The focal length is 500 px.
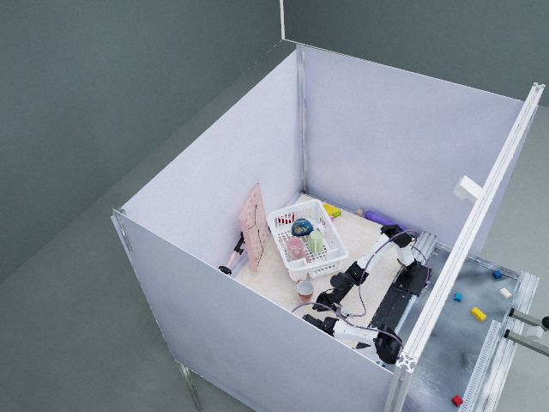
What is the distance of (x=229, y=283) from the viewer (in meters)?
1.48

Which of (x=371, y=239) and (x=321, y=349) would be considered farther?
(x=371, y=239)

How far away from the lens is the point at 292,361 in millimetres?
1622

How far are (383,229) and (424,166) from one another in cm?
44.9

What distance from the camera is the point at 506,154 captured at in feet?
5.49

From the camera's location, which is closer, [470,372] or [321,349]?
[321,349]

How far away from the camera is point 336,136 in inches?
102.85

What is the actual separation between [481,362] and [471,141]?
0.97 metres

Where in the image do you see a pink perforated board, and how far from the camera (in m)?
(250, 242), 2.422 m

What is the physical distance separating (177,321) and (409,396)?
1027 mm

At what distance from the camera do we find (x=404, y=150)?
95.35 inches

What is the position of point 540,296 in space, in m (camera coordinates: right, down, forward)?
(1.748, 0.594, 3.276)

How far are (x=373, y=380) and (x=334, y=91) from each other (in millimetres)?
1490

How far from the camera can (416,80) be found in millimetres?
2152

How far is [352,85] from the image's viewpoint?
2.34m

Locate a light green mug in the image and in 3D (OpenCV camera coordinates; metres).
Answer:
(313,245), at (0.204, 0.204, 2.607)

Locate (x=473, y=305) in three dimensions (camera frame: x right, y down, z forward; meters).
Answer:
(0.958, 0.480, 2.399)

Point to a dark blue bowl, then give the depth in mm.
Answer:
[304, 226], 2660 mm

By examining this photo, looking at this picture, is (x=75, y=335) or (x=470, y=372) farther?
(x=75, y=335)

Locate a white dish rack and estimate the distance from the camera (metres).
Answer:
[334,255], 2.557 metres

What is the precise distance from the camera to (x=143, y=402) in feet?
9.63
